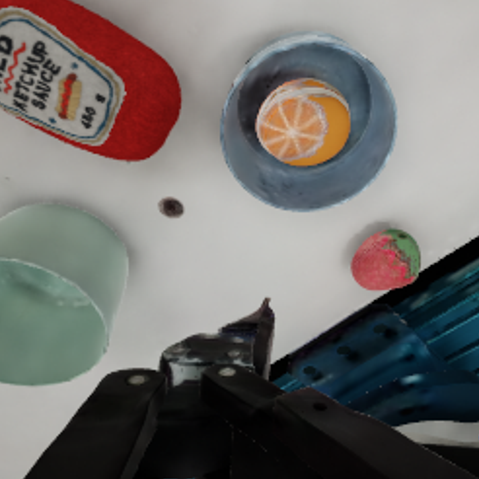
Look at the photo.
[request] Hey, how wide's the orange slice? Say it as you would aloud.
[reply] Sixty-one millimetres
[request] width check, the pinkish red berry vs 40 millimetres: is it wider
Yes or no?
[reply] Yes
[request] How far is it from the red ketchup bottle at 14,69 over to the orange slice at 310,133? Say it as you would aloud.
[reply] One hundred sixty-nine millimetres
